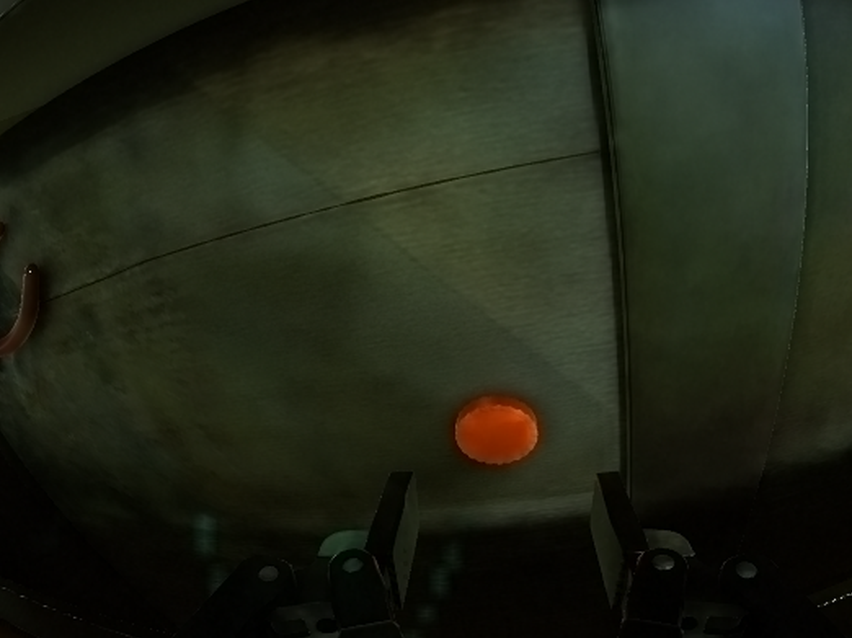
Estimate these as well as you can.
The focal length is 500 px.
Give your best guess for how wide the scalloped disc located at <510, 429> is. Give it in inches. -> 1.2 in
What's the depth to the scalloped disc located at <510, 429>? Give it in inches. -> 7.3 in
